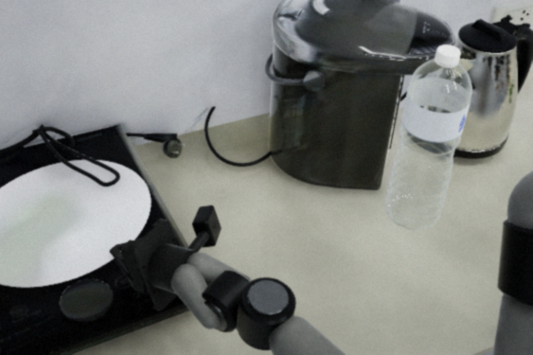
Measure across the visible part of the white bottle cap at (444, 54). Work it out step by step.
True size ≈ 3.2 cm
Edges: (436, 52), (459, 58)
Size in pixels = √((459 - 436)² + (58 - 52)²) = 24 px
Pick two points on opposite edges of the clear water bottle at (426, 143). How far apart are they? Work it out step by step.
True size ≈ 8.4 cm
Edges: (400, 138), (455, 150)
Size in pixels = √((455 - 400)² + (150 - 138)²) = 56 px
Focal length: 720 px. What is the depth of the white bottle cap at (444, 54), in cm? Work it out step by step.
Depth = focal length × true size / size in pixels = 720 × 3.2 / 24 = 96.0 cm
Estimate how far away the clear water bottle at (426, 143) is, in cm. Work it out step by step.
Depth = focal length × true size / size in pixels = 720 × 8.4 / 56 = 108.0 cm
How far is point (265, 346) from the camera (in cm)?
80.7
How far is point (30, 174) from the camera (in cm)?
115.0
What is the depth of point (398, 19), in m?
1.093
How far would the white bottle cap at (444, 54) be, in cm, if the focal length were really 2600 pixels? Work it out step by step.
Depth = focal length × true size / size in pixels = 2600 × 3.2 / 24 = 346.7 cm
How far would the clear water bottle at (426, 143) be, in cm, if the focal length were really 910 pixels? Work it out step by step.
Depth = focal length × true size / size in pixels = 910 × 8.4 / 56 = 136.5 cm
